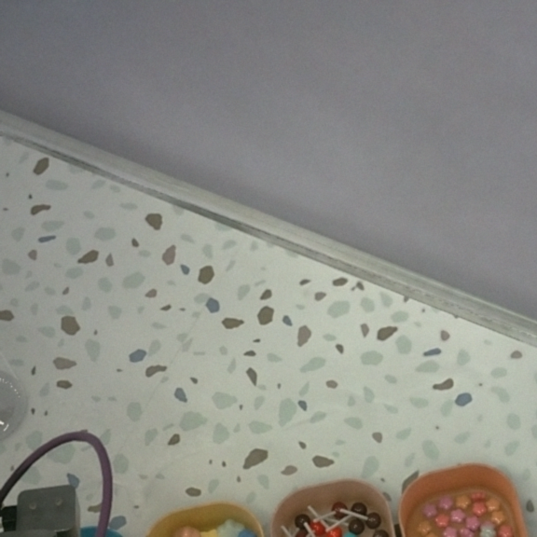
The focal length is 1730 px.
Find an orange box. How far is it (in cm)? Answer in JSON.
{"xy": [487, 476], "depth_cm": 145.8}
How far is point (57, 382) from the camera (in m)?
1.534
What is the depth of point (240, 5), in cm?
134.7
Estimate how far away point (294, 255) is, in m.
1.592
